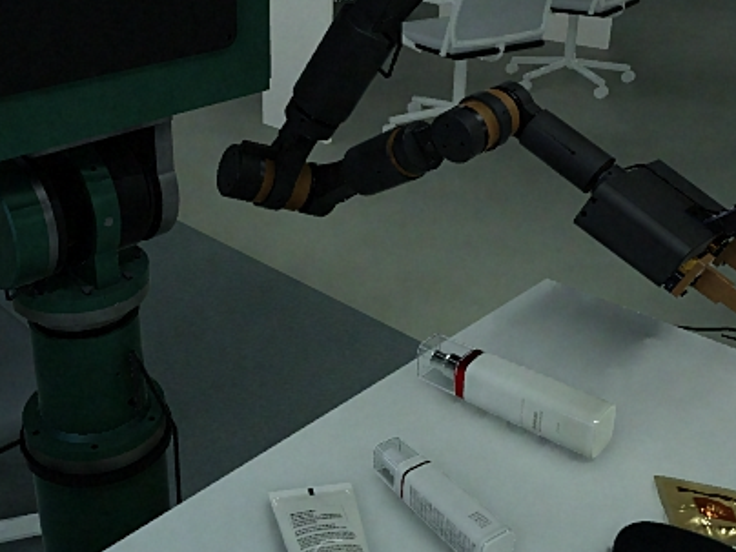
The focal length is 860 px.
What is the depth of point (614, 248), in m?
0.723
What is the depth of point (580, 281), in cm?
245.3
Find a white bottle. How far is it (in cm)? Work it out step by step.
Location: (485, 547)
Endpoints: (436, 531), (470, 495)
Span in pixels = √((470 − 436)² + (531 − 495)²) = 50 px
True span ≈ 3.5 cm
Distance = focal length × true span / span in pixels = 860 × 3.5 / 50 = 60.2 cm
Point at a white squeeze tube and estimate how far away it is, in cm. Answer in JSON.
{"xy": [339, 551], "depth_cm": 55.5}
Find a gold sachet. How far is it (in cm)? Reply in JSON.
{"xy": [711, 512], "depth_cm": 60.3}
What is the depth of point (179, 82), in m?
0.677
